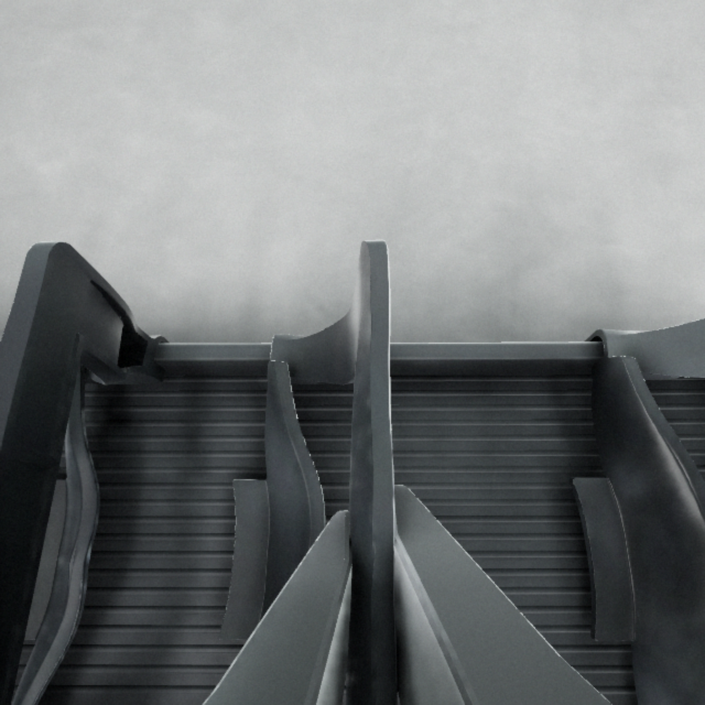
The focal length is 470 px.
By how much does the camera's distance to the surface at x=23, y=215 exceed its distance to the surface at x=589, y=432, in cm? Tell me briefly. 7.3 centimetres more distance.
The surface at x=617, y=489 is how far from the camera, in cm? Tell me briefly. 12.0 centimetres or so.
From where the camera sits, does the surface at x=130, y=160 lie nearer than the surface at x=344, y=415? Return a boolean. false
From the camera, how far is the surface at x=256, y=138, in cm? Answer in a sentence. Its depth is about 21.8 centimetres.
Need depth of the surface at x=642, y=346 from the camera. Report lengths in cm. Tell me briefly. Estimated at 12.1 centimetres.
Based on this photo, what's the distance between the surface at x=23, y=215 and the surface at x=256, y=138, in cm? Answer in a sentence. It's about 10.8 centimetres.
